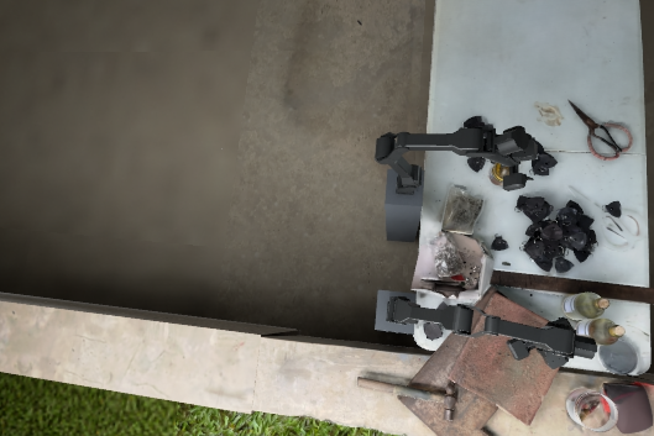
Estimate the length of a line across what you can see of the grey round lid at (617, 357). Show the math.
Physical size: about 11.3 cm
Endpoints: (602, 364), (636, 351)
Size in pixels = sqrt((636 - 602)^2 + (364 - 351)^2) = 36 px
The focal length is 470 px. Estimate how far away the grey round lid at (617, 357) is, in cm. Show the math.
Distance from the camera = focal length * physical size / size in pixels = 470 * 11.3 / 36 = 147.5 cm
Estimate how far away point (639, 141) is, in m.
1.62
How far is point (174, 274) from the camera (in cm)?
262.6
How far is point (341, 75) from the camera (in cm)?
267.5
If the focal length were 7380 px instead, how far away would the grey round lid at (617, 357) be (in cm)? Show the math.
Distance from the camera = focal length * physical size / size in pixels = 7380 * 11.3 / 36 = 2316.5 cm
